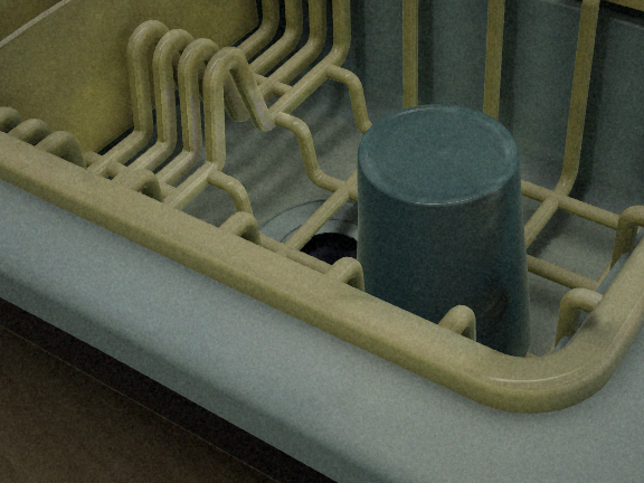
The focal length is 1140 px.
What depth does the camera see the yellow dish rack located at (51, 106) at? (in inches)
11.4 in

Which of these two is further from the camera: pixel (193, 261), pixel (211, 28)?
pixel (211, 28)

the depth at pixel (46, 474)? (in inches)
11.6 in

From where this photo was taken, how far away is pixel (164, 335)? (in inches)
8.2 in

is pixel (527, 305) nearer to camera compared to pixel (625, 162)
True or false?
true

